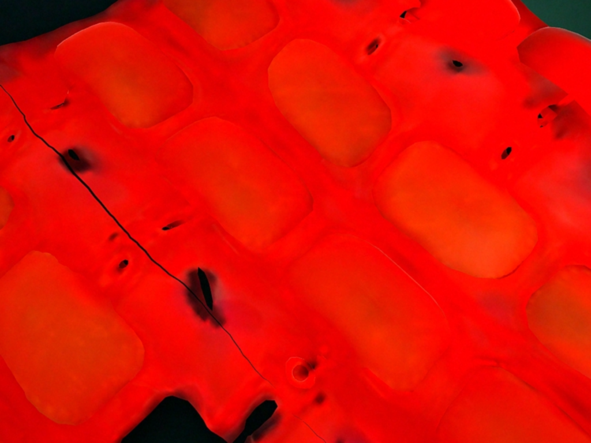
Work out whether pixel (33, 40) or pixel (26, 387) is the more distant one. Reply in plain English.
Pixel (33, 40) is further.
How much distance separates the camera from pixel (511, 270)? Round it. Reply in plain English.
Pixel (511, 270) sits about 6 inches away.
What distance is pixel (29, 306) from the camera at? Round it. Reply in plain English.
Maybe 5 inches.
